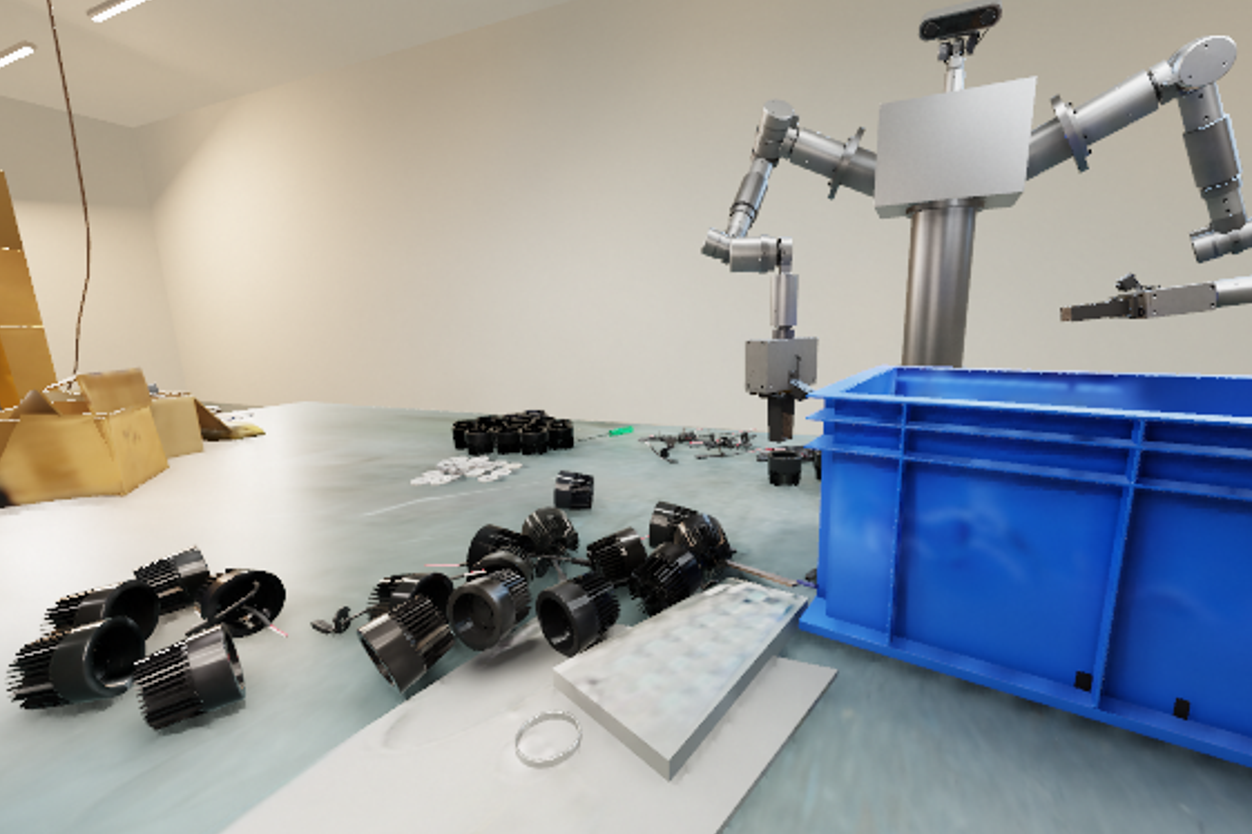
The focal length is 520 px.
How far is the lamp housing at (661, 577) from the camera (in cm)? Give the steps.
Physical span ≈ 7.4 cm
Edge pixels: (629, 594), (696, 560)
Apparent span = √((696 − 629)² + (594 − 560)²) = 75 px
Depth = focal length × physical span ÷ apparent span = 520 × 7.4 ÷ 75 = 51.3 cm
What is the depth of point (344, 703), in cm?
40.1
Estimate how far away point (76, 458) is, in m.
0.861
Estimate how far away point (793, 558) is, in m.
0.629
